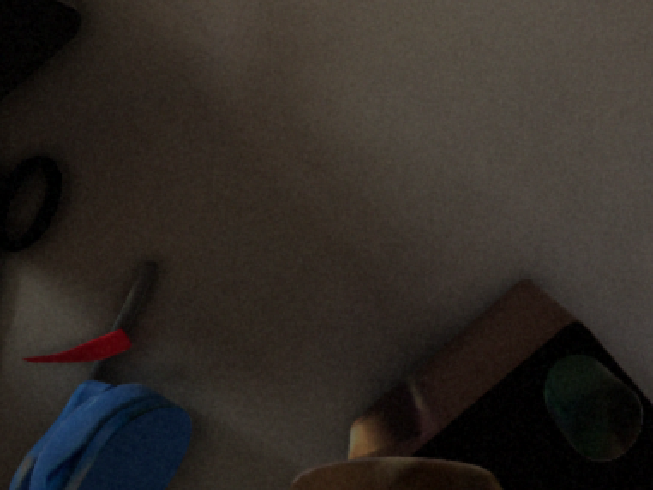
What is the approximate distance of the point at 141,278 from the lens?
315mm

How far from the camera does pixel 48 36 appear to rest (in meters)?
0.28

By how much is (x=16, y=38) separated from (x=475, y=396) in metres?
0.28

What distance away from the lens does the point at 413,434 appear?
0.868 ft

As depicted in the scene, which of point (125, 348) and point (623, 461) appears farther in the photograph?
point (125, 348)

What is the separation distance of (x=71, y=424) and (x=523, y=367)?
9.28 inches

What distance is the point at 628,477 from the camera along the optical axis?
24.7 cm

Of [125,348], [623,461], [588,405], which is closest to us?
[588,405]

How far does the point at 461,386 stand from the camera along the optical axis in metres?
0.26

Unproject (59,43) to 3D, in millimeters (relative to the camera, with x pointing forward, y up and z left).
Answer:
(290, 107, 136)

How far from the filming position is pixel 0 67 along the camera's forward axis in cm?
27.5

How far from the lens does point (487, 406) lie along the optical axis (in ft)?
0.80

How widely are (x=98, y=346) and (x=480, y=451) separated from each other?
223 millimetres

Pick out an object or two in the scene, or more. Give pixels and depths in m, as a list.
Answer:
- small dark green cylinder [595,430]: 0.201 m
- blue disc [101,454]: 0.278 m

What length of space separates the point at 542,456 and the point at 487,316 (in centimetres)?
8.3

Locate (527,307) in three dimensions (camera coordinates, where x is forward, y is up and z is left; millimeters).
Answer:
(273, -35, -115)

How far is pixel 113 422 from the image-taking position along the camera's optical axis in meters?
0.28
